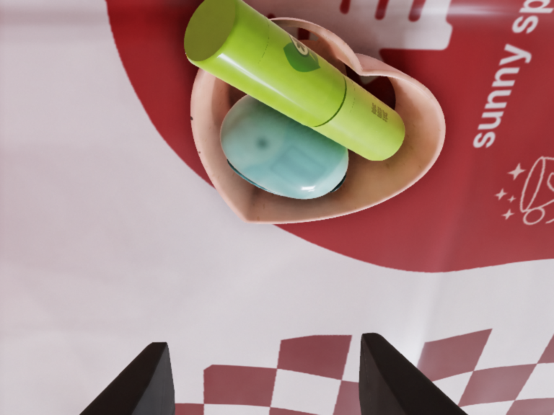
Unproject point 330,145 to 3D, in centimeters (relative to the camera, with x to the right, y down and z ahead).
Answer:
(1.5, -1.8, 18.6)

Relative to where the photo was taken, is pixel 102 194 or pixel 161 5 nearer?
pixel 161 5

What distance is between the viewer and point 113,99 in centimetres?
19.1

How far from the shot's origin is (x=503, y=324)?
279mm

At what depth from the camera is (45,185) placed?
211mm

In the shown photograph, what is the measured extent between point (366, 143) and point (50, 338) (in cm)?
17.0

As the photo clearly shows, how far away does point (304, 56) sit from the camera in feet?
0.51

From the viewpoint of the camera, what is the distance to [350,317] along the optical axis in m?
0.26

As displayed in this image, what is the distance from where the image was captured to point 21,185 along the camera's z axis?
211mm

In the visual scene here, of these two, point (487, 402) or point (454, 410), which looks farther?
point (487, 402)

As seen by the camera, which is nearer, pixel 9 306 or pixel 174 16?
pixel 174 16

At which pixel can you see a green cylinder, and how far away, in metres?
(228, 32), 0.138 metres

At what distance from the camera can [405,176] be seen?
0.20 meters

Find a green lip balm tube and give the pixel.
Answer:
[366,138]

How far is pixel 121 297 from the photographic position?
256mm

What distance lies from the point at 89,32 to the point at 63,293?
11.6 cm

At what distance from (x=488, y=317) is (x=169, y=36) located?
178 millimetres

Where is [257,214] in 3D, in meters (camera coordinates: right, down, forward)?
(-0.006, 0.002, 0.204)

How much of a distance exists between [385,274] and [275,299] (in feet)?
0.15
